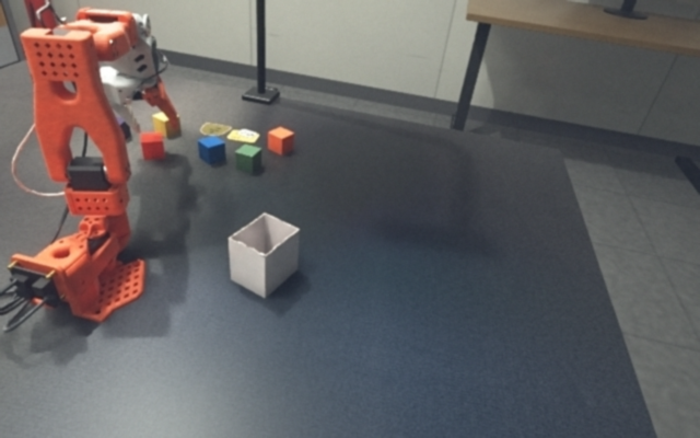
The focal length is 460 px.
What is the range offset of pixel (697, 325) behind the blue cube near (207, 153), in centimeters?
89.9

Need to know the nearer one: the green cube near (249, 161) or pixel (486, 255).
pixel (486, 255)

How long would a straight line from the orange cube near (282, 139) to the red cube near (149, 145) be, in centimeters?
19.6

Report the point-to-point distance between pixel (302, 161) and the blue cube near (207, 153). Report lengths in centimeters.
14.5

